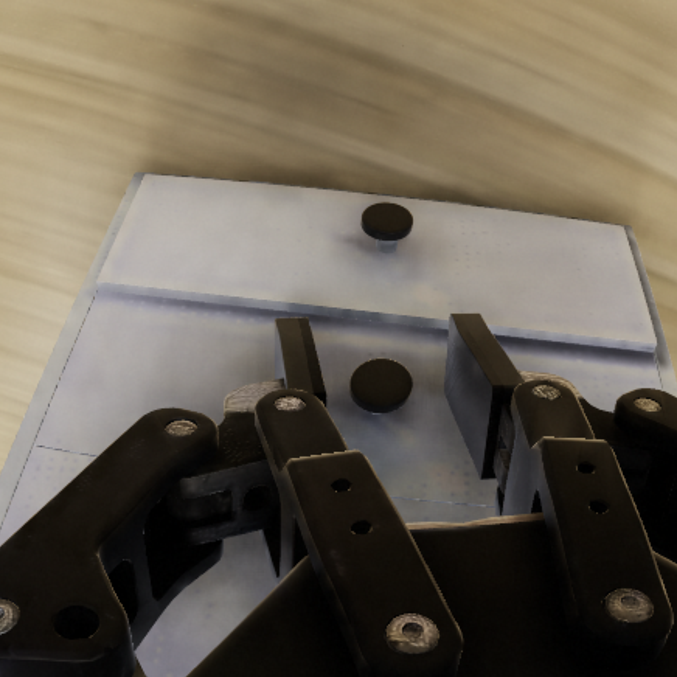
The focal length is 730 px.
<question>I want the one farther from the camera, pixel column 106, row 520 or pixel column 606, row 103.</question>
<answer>Pixel column 606, row 103</answer>
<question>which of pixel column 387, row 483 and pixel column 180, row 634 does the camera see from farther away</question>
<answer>Pixel column 387, row 483</answer>
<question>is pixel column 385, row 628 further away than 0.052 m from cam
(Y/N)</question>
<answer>Y</answer>
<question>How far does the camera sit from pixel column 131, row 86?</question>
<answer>~0.204 m</answer>
